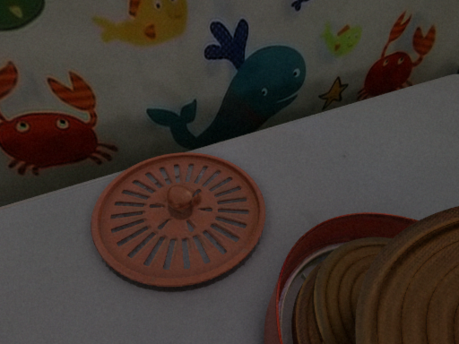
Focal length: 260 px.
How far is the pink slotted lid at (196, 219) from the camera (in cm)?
23.5
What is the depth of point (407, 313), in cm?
9.6
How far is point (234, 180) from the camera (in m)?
0.275
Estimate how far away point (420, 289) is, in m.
0.099
